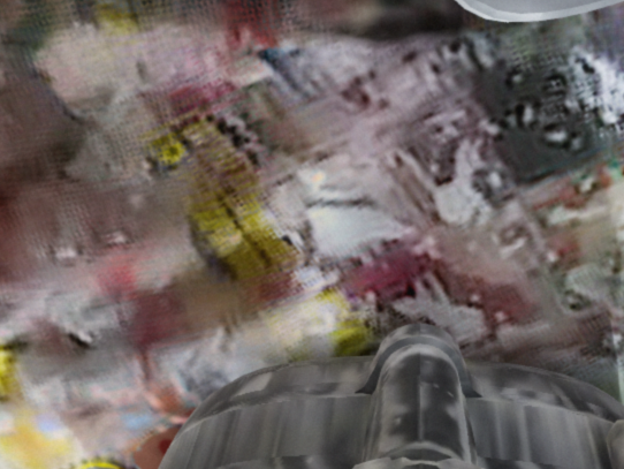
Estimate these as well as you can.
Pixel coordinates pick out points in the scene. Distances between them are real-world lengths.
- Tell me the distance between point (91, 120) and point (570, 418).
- ~11.8 cm.
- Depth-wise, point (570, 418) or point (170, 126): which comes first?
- Point (570, 418).
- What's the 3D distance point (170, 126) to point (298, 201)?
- ~3.2 cm.
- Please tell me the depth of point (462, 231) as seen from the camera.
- ~13.1 cm.
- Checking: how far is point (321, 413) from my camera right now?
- ~12.0 cm.
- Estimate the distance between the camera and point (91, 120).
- ~13.6 cm.
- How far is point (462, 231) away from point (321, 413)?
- ~4.9 cm.
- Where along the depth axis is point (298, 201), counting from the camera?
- ~13.5 cm.
